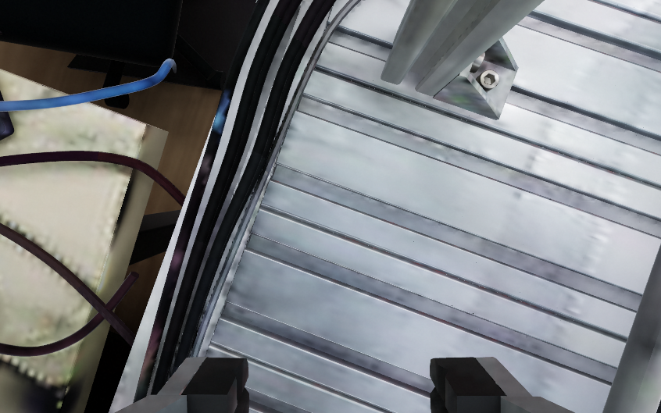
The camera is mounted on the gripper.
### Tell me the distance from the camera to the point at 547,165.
0.179 m or so.

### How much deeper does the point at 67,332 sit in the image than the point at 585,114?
0.028 m behind.

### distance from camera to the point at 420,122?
0.177 m or so.

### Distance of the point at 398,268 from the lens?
About 0.182 m.

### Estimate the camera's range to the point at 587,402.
0.187 m from the camera.

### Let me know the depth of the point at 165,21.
About 0.474 m from the camera.

